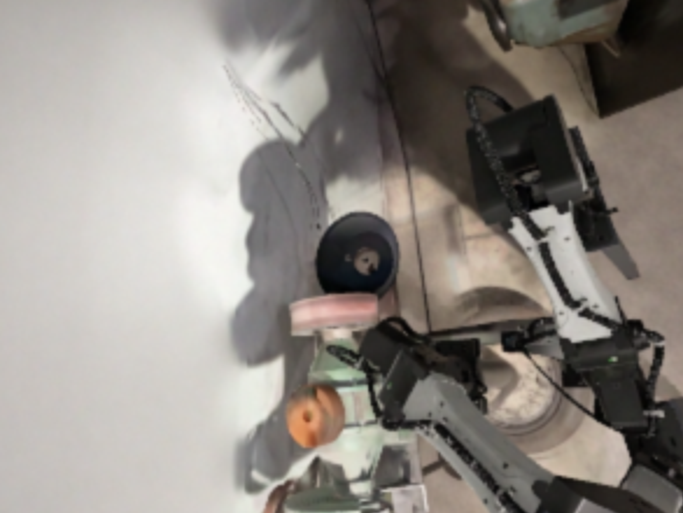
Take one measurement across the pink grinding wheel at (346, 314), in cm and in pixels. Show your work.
True size: about 14.3 cm
Opposite edges: (291, 319), (377, 312)
Size in pixels = sqrt((377 - 291)^2 + (319 - 312)^2) = 86 px
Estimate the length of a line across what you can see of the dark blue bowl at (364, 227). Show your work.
True size: about 17.0 cm
Opposite edges: (317, 248), (398, 259)
Size in pixels = sqrt((398 - 317)^2 + (259 - 248)^2) = 82 px
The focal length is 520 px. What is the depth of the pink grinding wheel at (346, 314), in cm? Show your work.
Depth = focal length * true size / size in pixels = 520 * 14.3 / 86 = 86.5 cm
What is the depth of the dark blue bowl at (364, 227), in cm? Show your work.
Depth = focal length * true size / size in pixels = 520 * 17.0 / 82 = 107.8 cm
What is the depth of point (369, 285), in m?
1.04
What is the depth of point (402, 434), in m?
0.90
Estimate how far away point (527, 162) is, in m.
0.52
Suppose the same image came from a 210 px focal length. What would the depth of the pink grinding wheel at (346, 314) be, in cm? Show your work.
Depth = focal length * true size / size in pixels = 210 * 14.3 / 86 = 34.9 cm
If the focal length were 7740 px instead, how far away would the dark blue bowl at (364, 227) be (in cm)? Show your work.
Depth = focal length * true size / size in pixels = 7740 * 17.0 / 82 = 1604.6 cm
